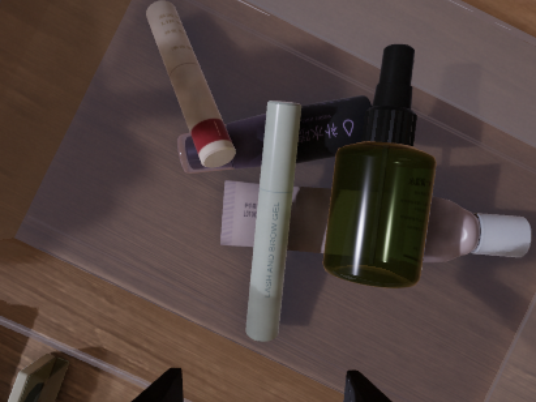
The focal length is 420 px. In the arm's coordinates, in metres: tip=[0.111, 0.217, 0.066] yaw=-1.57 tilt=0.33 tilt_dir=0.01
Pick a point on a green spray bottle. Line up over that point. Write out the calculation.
Green spray bottle: at (395, 184)
Where the gripper would land: (266, 308)
Error right in the picture ≈ 0.049 m
Error up in the picture ≈ 0.057 m
Picture right, in the arm's axes = (cos(yaw), sin(yaw)) = (cos(-1.57), sin(-1.57)) = (0.001, -1.000)
Picture up, in the arm's axes = (-sin(yaw), cos(yaw)) = (1.000, 0.001)
Move = error right × picture right + error up × picture up = 0.049 × (0.001, -1.000) + 0.057 × (1.000, 0.001) = (0.057, -0.049) m
New position = tip + move = (0.111, 0.217) + (0.057, -0.049) = (0.168, 0.168) m
Distance to move = √(0.057² + (-0.049)²) = 0.075 m
Lined up to begin with (within 0.02 m)? 0.075 ≥ 0.02, so no
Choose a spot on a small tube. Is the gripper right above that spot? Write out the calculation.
Small tube: at (185, 68)
Where the gripper would land: (266, 308)
Error right in the picture ≈ -0.038 m
Error up in the picture ≈ 0.108 m
Picture right, in the arm's axes = (cos(yaw), sin(yaw)) = (cos(-1.57), sin(-1.57)) = (0.001, -1.000)
Picture up, in the arm's axes = (-sin(yaw), cos(yaw)) = (1.000, 0.001)
Move = error right × picture right + error up × picture up = -0.038 × (0.001, -1.000) + 0.108 × (1.000, 0.001) = (0.108, 0.038) m
New position = tip + move = (0.111, 0.217) + (0.108, 0.038) = (0.219, 0.255) m
Distance to move = √(0.108² + 0.038²) = 0.114 m
Lined up (within 0.02 m)? 0.114 ≥ 0.02, so no
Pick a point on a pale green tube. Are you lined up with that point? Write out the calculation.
Pale green tube: at (279, 157)
Where the gripper would land: (266, 308)
Error right in the picture ≈ 0.004 m
Error up in the picture ≈ 0.068 m
Picture right, in the arm's axes = (cos(yaw), sin(yaw)) = (cos(-1.57), sin(-1.57)) = (0.001, -1.000)
Picture up, in the arm's axes = (-sin(yaw), cos(yaw)) = (1.000, 0.001)
Move = error right × picture right + error up × picture up = 0.004 × (0.001, -1.000) + 0.068 × (1.000, 0.001) = (0.068, -0.004) m
New position = tip + move = (0.111, 0.217) + (0.068, -0.004) = (0.179, 0.213) m
Distance to move = √(0.068² + (-0.004)²) = 0.068 m
Lined up (within 0.02 m)? 0.068 ≥ 0.02, so no
